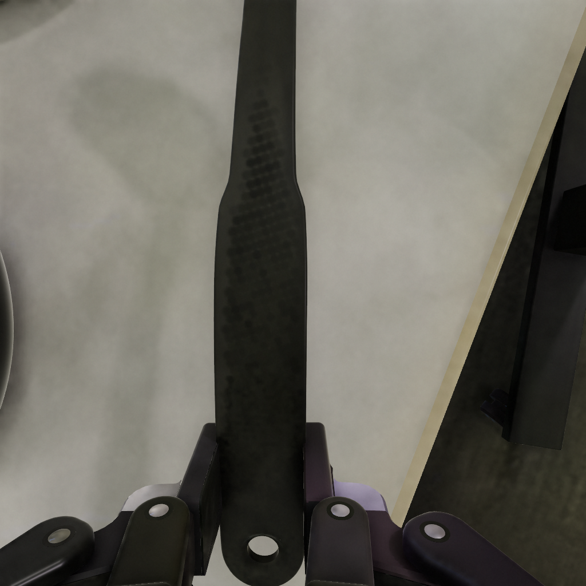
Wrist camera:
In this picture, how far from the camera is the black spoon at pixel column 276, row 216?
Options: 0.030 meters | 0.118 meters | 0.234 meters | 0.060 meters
0.118 meters

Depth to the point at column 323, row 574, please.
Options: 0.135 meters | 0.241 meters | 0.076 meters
0.076 meters

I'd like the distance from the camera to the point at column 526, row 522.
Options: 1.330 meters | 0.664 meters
0.664 meters

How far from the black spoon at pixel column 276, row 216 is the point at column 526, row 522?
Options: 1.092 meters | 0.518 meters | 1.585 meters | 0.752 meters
0.752 meters

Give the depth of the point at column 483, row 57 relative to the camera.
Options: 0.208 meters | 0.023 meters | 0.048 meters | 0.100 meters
0.208 meters

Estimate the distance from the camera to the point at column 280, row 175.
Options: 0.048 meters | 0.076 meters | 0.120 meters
0.120 meters

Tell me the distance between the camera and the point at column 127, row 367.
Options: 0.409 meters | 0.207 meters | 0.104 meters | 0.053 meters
0.207 meters

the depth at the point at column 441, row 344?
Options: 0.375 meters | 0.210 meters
0.210 meters

